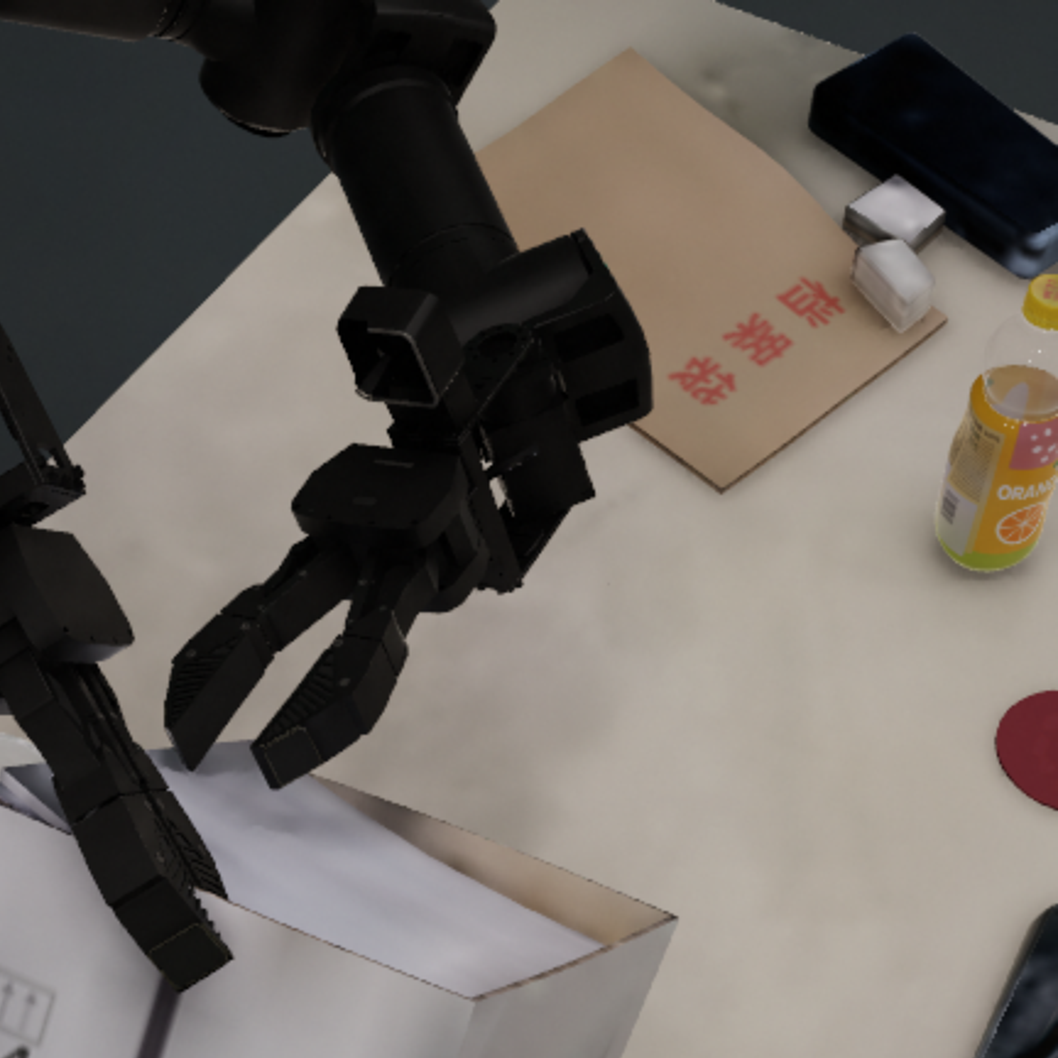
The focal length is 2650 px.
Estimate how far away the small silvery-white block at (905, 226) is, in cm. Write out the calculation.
Actual size ≈ 5.9 cm
Edge pixels: (862, 194), (929, 244)
Size in pixels = √((929 − 862)² + (244 − 194)²) = 84 px
Distance = focal length × actual size ÷ size in pixels = 2650 × 5.9 ÷ 84 = 186.1 cm
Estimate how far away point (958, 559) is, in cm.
162.4
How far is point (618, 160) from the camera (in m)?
1.89
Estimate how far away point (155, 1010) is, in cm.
102.0
